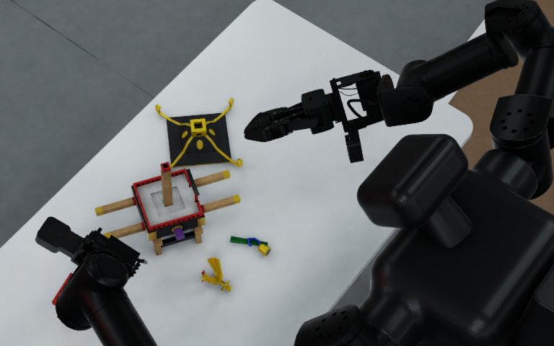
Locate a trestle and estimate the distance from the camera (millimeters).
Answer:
(195, 233), 2285 millimeters

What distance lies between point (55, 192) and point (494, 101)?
4.447 ft

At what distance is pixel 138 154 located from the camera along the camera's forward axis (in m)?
2.433

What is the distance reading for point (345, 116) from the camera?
222.4cm

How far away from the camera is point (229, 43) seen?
2610mm

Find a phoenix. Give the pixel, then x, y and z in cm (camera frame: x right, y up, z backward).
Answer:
(216, 264), at (-11.9, -18.0, -224.8)

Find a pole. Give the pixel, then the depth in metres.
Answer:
(208, 209), 2.284 metres

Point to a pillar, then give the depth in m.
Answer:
(168, 201), 2.264 m

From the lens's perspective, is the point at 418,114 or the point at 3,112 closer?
the point at 418,114

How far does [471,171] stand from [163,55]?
199.6 centimetres

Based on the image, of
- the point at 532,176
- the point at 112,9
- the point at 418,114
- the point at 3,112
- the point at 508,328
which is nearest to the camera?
the point at 508,328

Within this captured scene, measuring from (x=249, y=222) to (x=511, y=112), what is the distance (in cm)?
72.2

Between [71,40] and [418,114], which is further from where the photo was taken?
[71,40]

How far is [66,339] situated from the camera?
2194 millimetres

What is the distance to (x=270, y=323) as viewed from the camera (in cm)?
223.2

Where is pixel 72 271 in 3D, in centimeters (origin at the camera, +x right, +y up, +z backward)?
(-40.5, -19.5, -227.4)

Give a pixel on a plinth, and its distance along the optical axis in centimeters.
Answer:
(148,208), 226.5 centimeters

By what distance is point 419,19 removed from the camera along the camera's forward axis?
371.3 cm

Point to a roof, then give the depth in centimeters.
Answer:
(200, 141), 241.9 centimeters

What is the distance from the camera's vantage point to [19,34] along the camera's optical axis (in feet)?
11.899

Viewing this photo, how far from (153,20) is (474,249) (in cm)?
221.2

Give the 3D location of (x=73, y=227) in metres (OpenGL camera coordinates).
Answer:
(-0.413, -0.110, -2.329)

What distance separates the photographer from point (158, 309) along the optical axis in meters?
2.237
